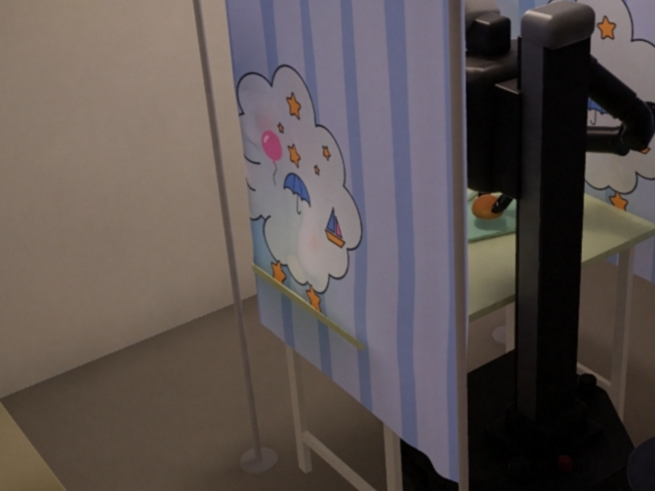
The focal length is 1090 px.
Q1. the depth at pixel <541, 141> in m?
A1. about 2.52 m

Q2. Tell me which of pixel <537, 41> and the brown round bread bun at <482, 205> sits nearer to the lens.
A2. pixel <537, 41>

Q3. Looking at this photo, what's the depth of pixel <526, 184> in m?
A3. about 2.61 m

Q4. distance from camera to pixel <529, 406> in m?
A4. about 2.91 m

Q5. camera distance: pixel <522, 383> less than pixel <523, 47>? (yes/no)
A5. no

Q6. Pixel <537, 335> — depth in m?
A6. about 2.78 m

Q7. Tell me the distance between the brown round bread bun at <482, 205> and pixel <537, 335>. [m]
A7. about 0.52 m

